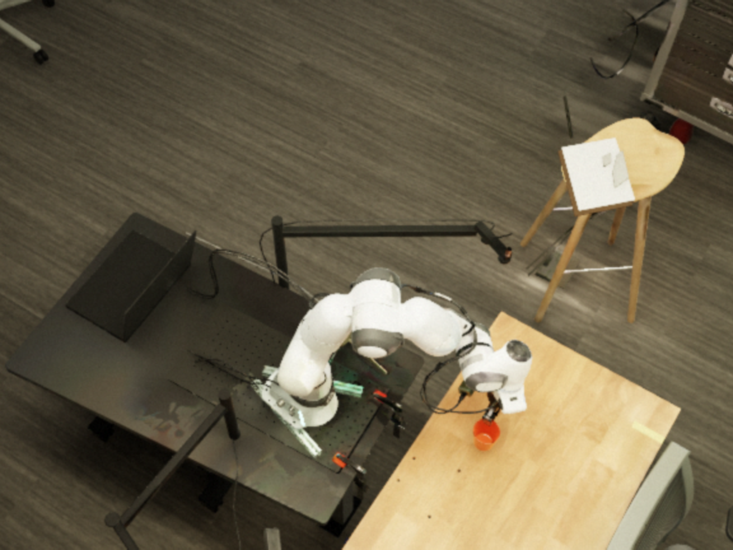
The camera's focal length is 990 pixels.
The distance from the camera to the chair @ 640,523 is 2.43 m.
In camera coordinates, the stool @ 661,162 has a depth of 3.35 m.
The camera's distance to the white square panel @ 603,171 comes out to 3.29 m.
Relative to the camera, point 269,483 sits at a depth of 2.81 m.
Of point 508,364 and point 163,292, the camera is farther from point 163,292.
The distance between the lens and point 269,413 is 2.91 m.
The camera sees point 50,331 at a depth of 3.06 m.
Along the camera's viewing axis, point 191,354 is 3.01 m out.
